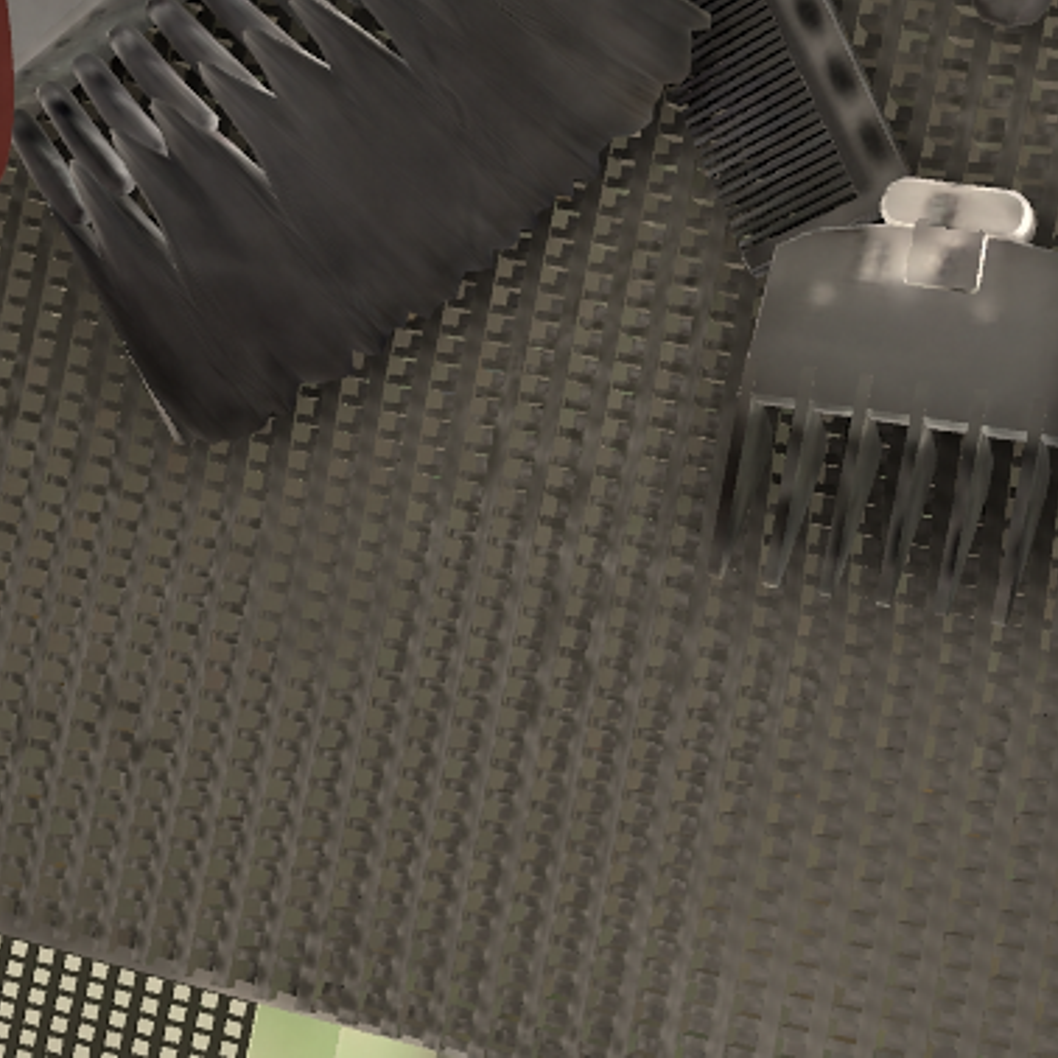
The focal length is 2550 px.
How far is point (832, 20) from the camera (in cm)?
34.3
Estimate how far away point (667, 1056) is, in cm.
33.3
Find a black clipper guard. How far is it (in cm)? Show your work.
Location: (961, 256)
Edges: (897, 587), (965, 185)
Size in pixels = sqrt((965 - 897)^2 + (587 - 185)^2) = 408 px
Actual size ≈ 5.3 cm
Depth = focal length * actual size / size in pixels = 2550 * 5.3 / 408 = 33.1 cm
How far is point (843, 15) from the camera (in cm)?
34.7
